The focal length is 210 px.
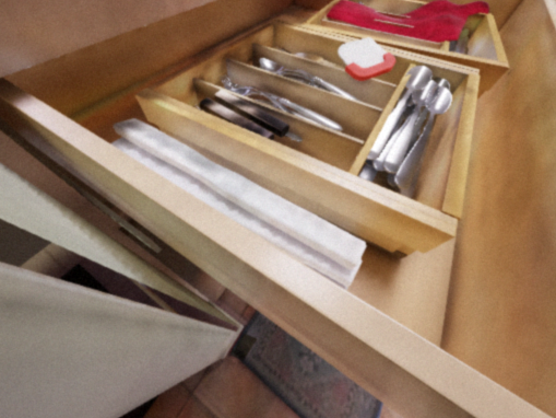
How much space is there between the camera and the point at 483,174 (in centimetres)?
25.5

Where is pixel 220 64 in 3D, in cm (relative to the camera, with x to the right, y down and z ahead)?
(-8.6, -20.8, 28.9)

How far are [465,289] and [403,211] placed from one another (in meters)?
0.103

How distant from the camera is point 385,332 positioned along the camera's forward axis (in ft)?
0.247

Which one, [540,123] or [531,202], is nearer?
[531,202]

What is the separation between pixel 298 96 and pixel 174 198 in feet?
0.826

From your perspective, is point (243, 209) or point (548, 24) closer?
point (243, 209)

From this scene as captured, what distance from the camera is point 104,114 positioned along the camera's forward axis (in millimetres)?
296

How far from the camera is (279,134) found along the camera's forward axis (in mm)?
223

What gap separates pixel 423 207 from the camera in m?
0.161

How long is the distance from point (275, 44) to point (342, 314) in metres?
0.450

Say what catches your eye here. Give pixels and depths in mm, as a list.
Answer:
- red cloth (434, 23): 402 mm
- fork (283, 107): 270 mm

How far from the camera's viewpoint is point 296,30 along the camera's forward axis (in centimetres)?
34.1

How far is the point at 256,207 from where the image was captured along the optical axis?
0.156 meters

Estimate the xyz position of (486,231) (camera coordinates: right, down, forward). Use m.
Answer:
(0.192, 0.020, 0.203)

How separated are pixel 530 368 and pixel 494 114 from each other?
13.03 inches

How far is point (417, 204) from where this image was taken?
16.3 cm

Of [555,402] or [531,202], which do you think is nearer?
[555,402]
